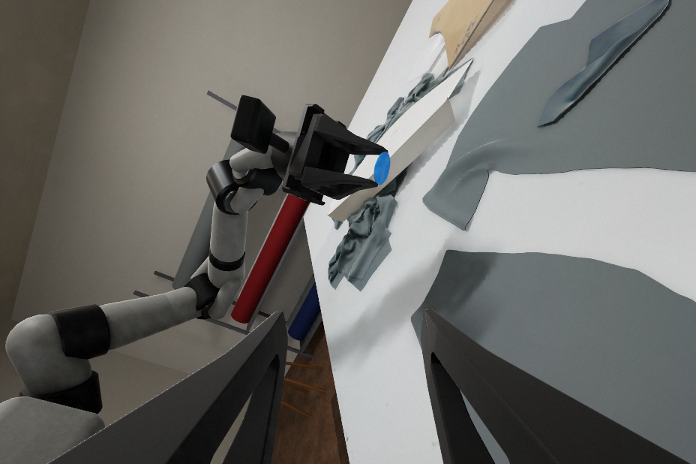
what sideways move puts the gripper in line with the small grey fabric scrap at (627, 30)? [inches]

Right 9.9 in

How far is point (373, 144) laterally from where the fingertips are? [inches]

Right 1.0 in

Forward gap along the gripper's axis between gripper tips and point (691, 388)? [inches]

0.9 in

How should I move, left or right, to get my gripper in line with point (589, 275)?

Right

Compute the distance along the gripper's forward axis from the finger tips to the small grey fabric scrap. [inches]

11.2 in

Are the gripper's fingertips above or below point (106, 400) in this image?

Above

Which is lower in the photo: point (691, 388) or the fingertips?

Point (691, 388)

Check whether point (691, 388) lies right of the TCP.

Yes

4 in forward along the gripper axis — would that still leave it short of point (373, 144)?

Yes

